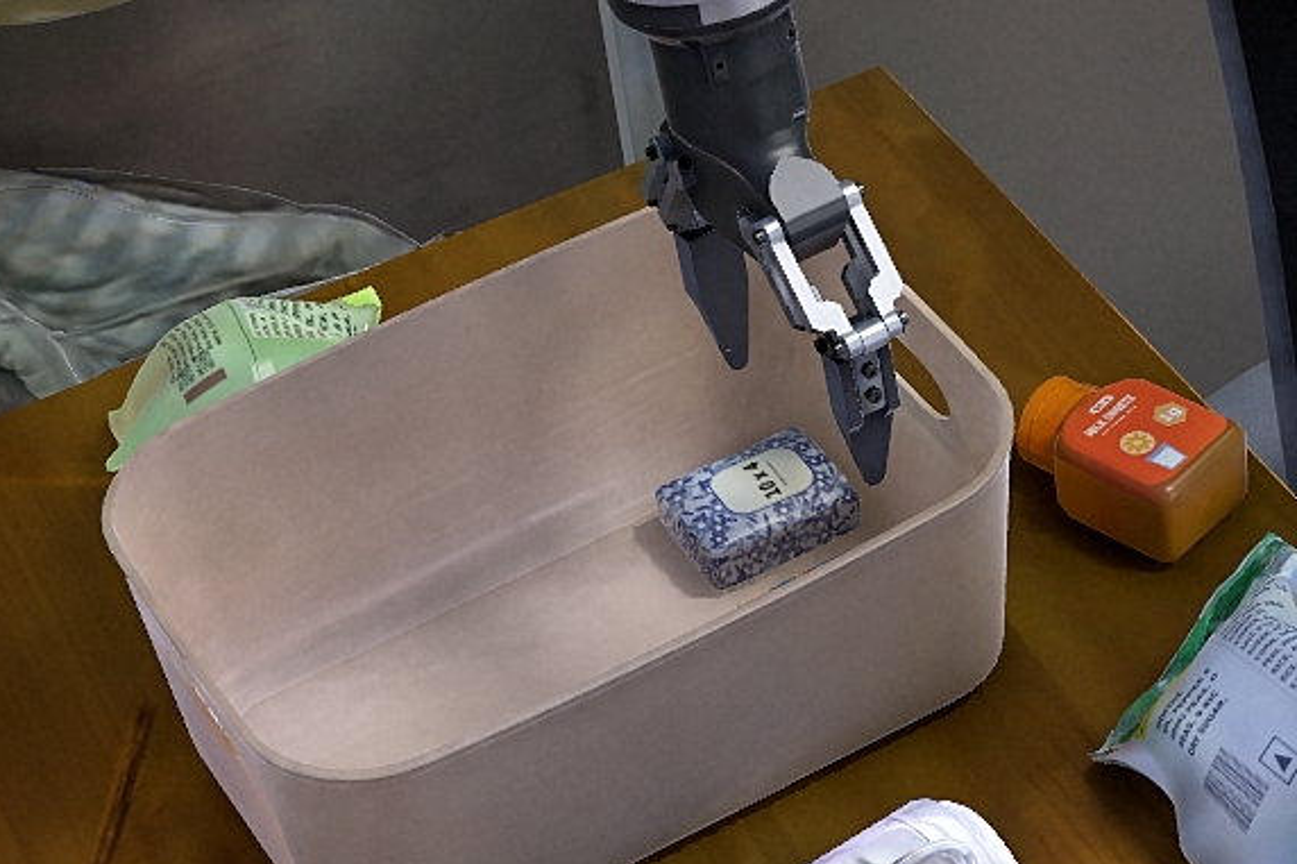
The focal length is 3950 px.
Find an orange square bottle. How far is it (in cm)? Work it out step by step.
Location: (1116, 447)
Opposite edges: (1063, 424), (1233, 509)
Size in pixels = sqrt((1233 - 1063)^2 + (509 - 424)^2) = 190 px
True size: about 7.2 cm
Depth = focal length * true size / size in pixels = 3950 * 7.2 / 190 = 149.7 cm
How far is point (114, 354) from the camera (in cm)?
188.7
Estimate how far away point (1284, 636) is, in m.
1.36
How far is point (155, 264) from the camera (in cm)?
188.1
